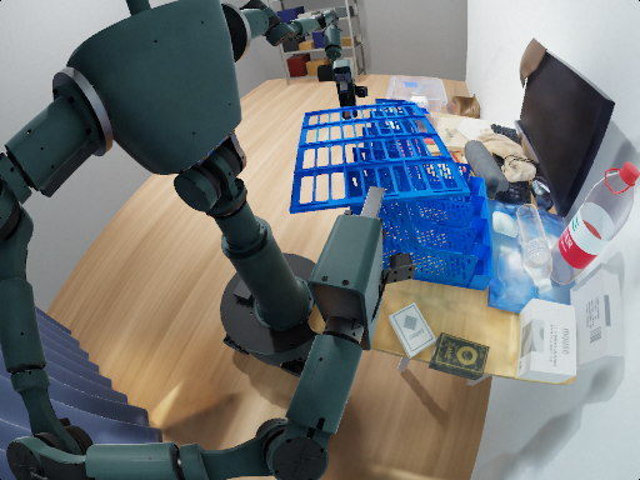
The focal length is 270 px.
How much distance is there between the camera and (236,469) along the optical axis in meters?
0.179

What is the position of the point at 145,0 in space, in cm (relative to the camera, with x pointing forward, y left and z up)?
(28.1, 30.8, 42.2)

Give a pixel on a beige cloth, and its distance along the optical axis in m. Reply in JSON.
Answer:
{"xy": [510, 146], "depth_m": 0.698}

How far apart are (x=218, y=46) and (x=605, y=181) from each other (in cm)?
74.0

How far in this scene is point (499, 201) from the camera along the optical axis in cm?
64.5

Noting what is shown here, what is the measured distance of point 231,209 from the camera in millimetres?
622

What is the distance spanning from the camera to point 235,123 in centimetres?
52.6

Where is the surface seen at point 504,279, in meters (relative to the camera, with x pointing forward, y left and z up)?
(0.491, -0.393, -0.084)

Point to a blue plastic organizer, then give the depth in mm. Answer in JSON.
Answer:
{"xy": [318, 144], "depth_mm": 470}

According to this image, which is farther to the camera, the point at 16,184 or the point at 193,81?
the point at 193,81

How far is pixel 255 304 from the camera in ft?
3.568

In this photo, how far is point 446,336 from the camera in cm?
43.6

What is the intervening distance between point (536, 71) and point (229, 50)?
90.6 cm

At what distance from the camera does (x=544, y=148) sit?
574mm

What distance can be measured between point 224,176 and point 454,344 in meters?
0.575

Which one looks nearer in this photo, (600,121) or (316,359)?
(316,359)

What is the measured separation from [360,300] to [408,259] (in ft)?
0.319

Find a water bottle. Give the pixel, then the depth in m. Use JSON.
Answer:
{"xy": [613, 208], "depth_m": 0.265}

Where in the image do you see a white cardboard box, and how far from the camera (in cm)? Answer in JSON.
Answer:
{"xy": [555, 359], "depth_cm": 32.7}

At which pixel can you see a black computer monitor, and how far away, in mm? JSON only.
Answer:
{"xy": [550, 120], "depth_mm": 518}

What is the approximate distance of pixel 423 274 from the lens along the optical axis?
55.1cm

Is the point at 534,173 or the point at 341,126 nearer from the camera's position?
the point at 341,126
